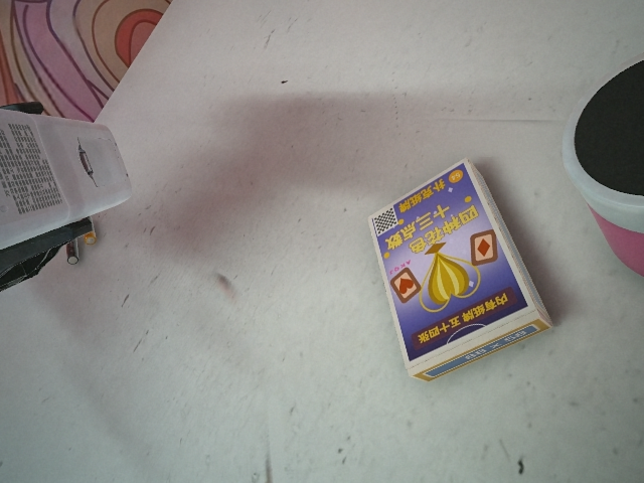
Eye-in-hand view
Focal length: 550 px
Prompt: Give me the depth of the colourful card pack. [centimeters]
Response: 24 centimeters

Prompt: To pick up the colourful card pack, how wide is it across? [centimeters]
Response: 6 centimeters

